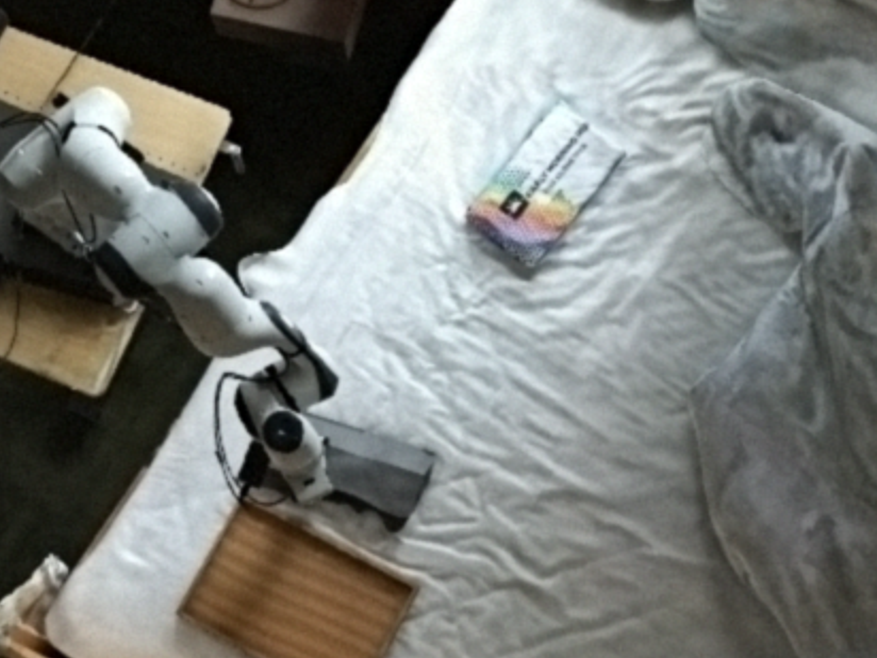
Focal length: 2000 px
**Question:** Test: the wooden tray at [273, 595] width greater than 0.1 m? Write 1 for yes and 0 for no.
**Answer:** 1

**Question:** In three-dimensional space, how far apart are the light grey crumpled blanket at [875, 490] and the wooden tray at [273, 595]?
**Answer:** 1.08 m

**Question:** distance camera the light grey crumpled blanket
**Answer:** 3.45 m

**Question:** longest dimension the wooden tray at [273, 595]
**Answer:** 0.35 m

